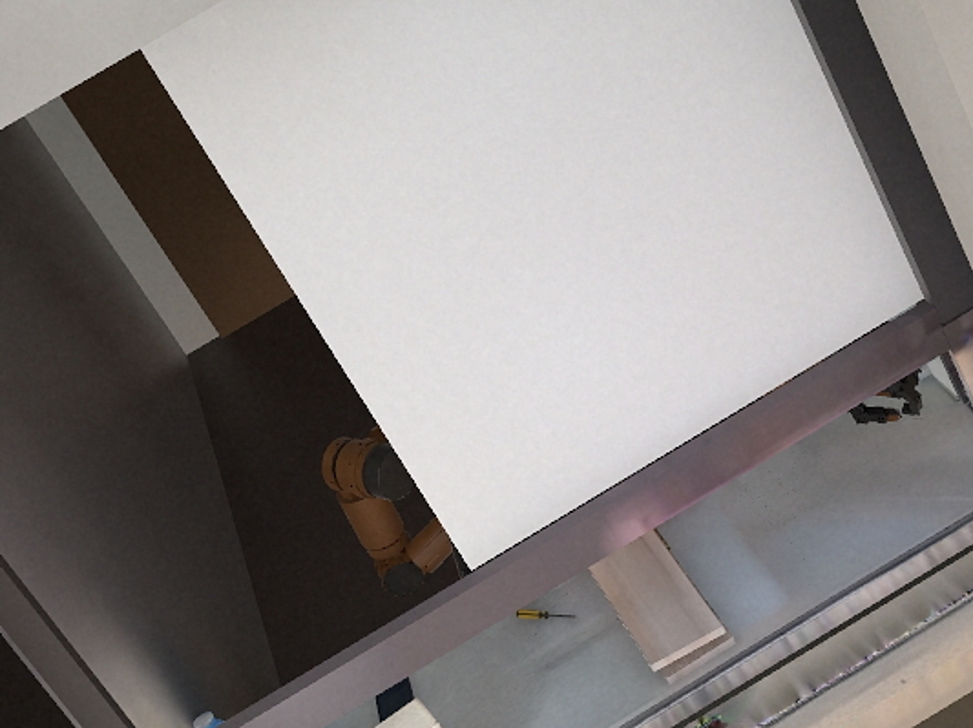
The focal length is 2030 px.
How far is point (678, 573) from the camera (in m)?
4.312
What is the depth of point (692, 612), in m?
4.180
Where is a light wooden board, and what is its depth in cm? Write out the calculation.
Pixel: (643, 603)
Edge pixels: (626, 628), (695, 584)
Span in the image = sqrt((695 - 626)^2 + (628 - 584)^2) = 82 px
True span: about 17.3 cm
Depth = focal length * true span / span in the image = 2030 * 17.3 / 82 = 428.3 cm
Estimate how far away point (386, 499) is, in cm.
446.2
